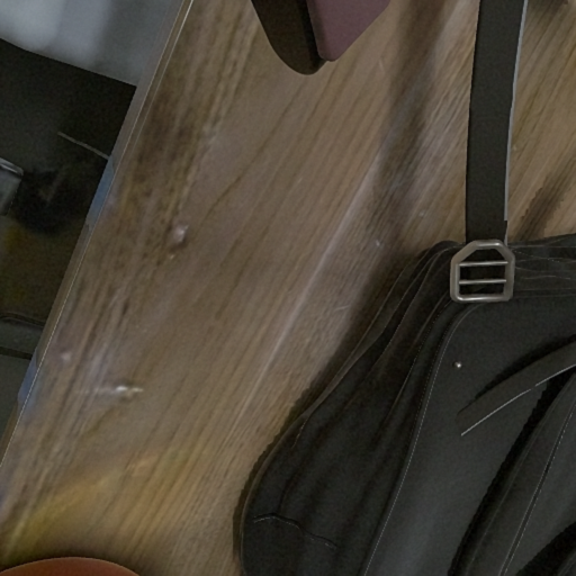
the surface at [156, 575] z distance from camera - 33 centimeters
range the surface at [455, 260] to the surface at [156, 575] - 27 centimeters
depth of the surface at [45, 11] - 51 centimeters
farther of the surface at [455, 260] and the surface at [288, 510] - The surface at [288, 510]
